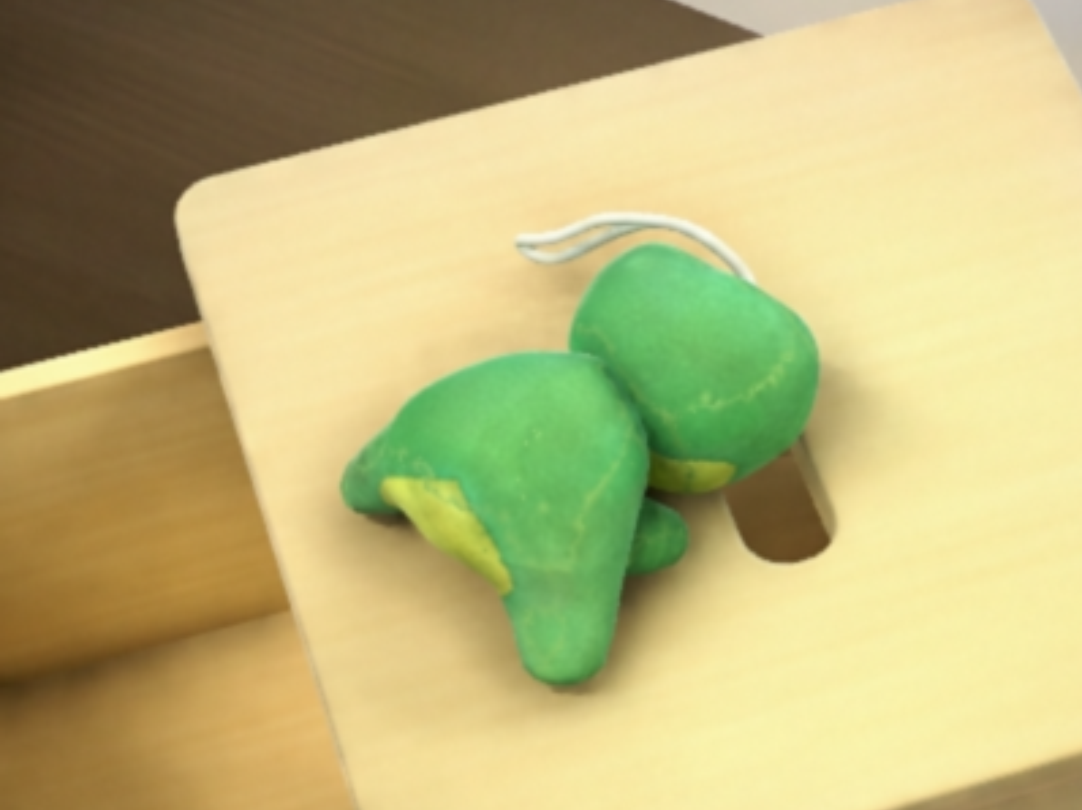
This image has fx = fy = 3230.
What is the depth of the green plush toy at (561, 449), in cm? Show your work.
Physical size ≈ 6.4 cm
Edges: (463, 565), (732, 250)
Apparent size = √((732 - 463)² + (565 - 250)²) = 414 px
Depth = focal length · physical size / apparent size = 3230 · 6.4 / 414 = 49.9 cm
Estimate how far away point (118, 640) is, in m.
0.586
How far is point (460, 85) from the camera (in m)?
0.693
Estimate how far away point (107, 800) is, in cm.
57.3
